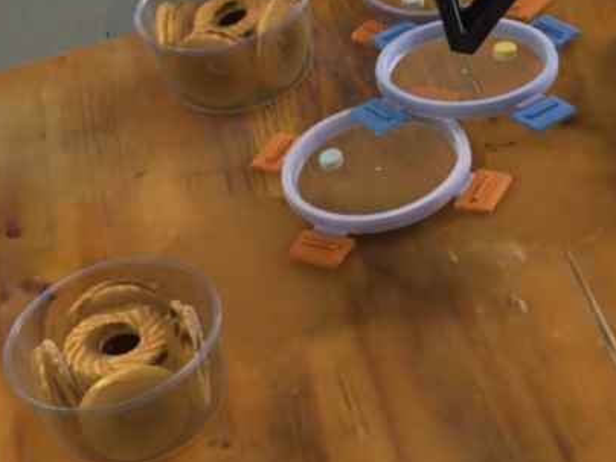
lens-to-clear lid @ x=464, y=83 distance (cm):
114
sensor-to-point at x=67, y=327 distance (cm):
100
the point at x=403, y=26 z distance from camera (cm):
120
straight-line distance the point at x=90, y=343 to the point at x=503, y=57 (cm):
35
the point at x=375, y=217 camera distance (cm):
106
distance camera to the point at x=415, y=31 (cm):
119
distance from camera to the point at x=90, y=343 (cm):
98
